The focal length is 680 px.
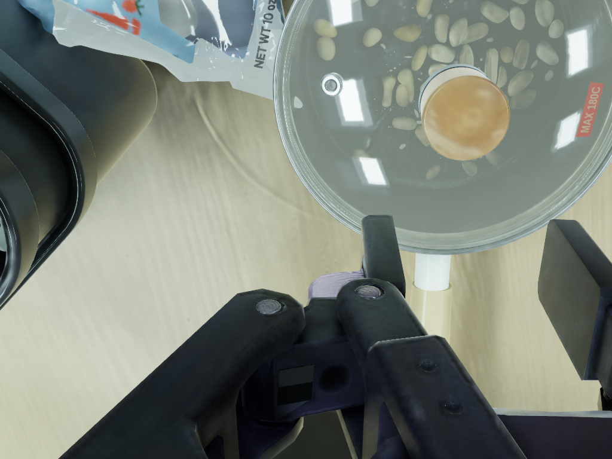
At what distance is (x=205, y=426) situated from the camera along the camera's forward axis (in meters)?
0.096

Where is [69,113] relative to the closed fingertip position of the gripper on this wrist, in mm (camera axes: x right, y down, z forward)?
(-132, -50, 96)

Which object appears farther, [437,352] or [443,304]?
[443,304]

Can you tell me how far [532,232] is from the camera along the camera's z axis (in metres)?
0.345

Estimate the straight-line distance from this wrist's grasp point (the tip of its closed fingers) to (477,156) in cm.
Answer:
12.3

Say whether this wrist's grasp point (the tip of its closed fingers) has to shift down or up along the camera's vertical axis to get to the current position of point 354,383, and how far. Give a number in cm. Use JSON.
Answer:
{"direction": "down", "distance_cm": 2.3}

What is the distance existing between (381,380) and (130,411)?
3.5cm

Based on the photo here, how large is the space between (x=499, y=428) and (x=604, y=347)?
0.189 feet

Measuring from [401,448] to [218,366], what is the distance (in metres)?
0.030

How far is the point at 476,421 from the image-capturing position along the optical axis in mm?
85

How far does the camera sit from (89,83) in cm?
31.2

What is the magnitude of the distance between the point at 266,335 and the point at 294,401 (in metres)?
0.017

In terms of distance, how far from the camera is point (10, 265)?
0.723 feet

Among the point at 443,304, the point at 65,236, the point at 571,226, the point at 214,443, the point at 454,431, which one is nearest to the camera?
the point at 454,431

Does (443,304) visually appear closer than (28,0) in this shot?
No

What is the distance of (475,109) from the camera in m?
0.274

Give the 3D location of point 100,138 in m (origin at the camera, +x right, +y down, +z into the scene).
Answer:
(-0.089, -0.039, 0.296)

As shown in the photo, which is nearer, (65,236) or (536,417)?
(536,417)

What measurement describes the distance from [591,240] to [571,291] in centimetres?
1.3

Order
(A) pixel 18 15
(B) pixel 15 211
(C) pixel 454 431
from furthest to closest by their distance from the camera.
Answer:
(A) pixel 18 15, (B) pixel 15 211, (C) pixel 454 431

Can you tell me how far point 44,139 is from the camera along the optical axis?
257mm

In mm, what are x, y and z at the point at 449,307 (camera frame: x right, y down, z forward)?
(80, 43, 379)

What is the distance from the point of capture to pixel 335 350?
0.120 metres

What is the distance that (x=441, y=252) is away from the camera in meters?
0.353

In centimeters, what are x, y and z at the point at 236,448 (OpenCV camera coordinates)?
(-1.1, 3.5, 10.7)

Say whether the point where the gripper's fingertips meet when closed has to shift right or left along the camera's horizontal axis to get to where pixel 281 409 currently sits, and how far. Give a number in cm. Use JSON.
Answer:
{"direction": "left", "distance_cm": 4.4}

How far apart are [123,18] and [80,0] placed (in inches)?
0.79
